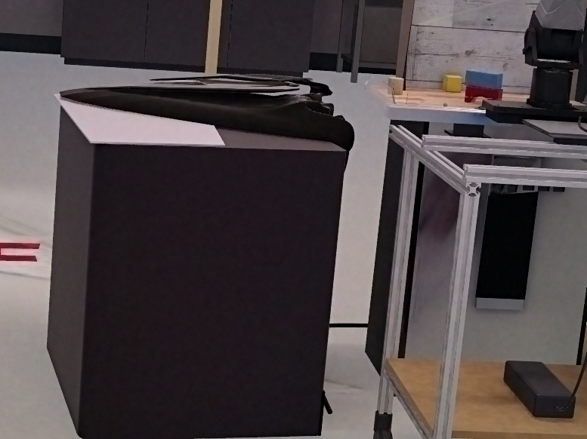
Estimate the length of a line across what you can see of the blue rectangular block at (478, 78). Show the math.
True span ≈ 6.5 cm
Edges: (465, 76), (502, 82)
Apparent span = √((502 - 465)² + (82 - 76)²) = 37 px
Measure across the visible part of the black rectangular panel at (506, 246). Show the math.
True span ≈ 9.1 cm
Edges: (482, 243), (530, 249)
Apparent span = √((530 - 482)² + (249 - 243)²) = 48 px
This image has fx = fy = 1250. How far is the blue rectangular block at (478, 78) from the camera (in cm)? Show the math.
Distance from the camera = focal length · true span / apparent span = 1250 · 6.5 / 37 = 219.6 cm
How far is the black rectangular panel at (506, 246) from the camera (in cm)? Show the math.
Distance from the camera = focal length · true span / apparent span = 1250 · 9.1 / 48 = 237.0 cm
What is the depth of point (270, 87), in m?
2.168
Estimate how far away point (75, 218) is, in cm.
208.9
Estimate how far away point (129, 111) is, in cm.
217.5
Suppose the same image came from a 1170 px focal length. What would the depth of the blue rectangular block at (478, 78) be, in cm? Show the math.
Distance from the camera = focal length · true span / apparent span = 1170 · 6.5 / 37 = 205.5 cm
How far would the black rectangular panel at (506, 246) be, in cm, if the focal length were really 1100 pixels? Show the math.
Distance from the camera = focal length · true span / apparent span = 1100 · 9.1 / 48 = 208.5 cm
